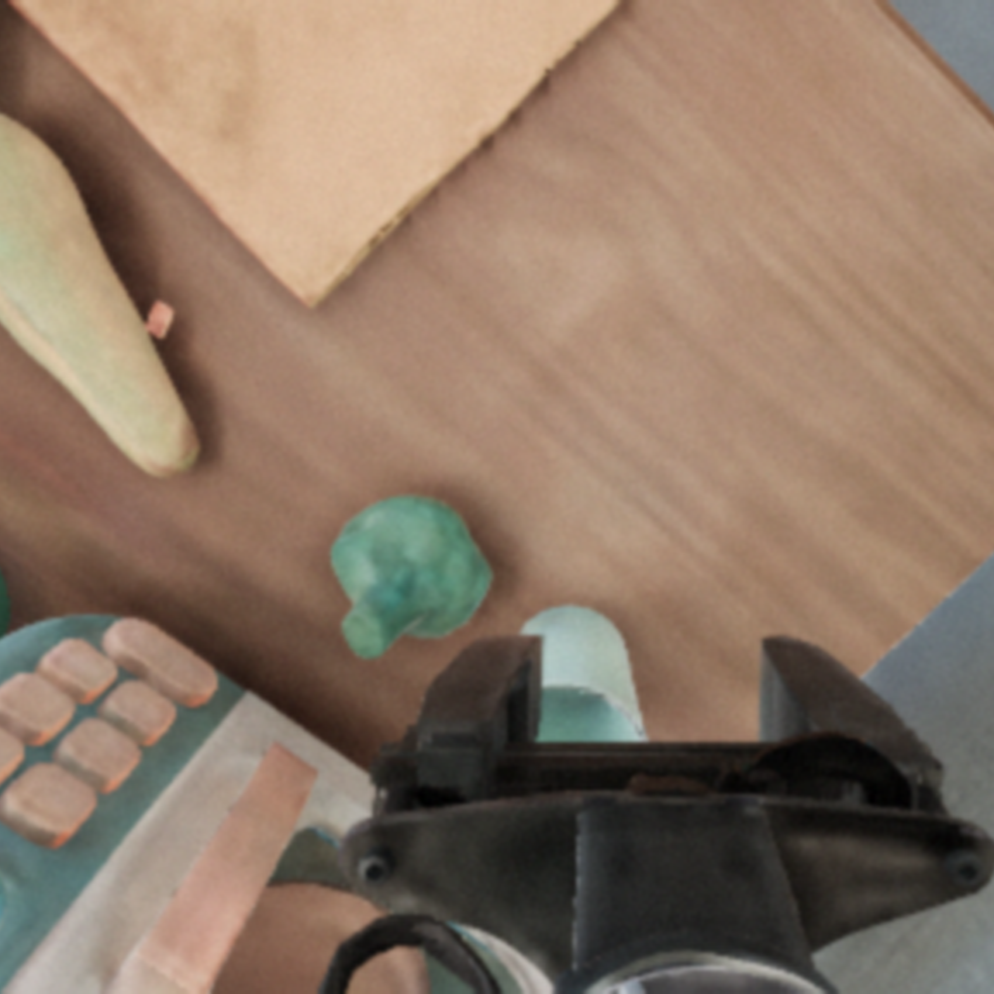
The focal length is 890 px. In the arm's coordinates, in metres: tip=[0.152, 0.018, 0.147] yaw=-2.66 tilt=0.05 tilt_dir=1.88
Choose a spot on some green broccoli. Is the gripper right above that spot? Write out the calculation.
Green broccoli: at (405, 574)
Going straight down, the gripper lands at: (635, 540)
Error right in the image ≈ -0.071 m
Error up in the image ≈ 0.001 m
Image right, in the arm's axes = (cos(yaw), sin(yaw)) = (cos(-2.66), sin(-2.66)) = (-0.886, -0.463)
Image up, in the arm's axes = (-sin(yaw), cos(yaw)) = (0.463, -0.886)
Move = error right × image right + error up × image up = -0.071 × (-0.886, -0.463) + 0.001 × (0.463, -0.886) = (0.063, 0.032) m
Goal = tip + move = (0.152, 0.018) + (0.063, 0.032) = (0.215, 0.050) m
Length of the move = √(0.063² + 0.032²) = 0.071 m
Lined up (within 0.02 m)? 0.071 ≥ 0.02, so no
